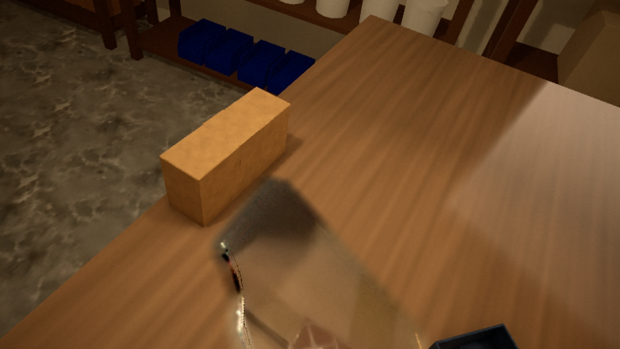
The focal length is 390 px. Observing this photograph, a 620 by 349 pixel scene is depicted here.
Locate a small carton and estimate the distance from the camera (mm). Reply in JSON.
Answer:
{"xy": [217, 157], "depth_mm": 477}

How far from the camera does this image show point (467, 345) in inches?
18.02

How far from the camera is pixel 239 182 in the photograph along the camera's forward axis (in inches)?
21.48

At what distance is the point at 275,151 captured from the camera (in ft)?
1.99

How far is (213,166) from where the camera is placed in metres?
0.47

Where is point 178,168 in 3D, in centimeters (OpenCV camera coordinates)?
(-15.2, -0.7, 45.9)

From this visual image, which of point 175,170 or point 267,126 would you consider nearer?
point 175,170

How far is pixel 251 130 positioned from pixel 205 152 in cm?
7.0

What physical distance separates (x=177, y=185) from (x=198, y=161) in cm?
4.6

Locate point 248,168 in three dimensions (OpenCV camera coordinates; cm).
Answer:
(-8.6, -0.8, 54.9)

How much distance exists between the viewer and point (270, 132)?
556 mm

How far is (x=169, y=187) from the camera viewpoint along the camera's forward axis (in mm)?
501

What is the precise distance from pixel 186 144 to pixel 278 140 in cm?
15.0

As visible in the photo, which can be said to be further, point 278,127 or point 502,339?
point 278,127

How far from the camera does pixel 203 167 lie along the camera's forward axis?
0.46m

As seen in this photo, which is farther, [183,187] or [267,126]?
[267,126]

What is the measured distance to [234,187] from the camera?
1.775 ft

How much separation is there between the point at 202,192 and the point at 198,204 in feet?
0.07
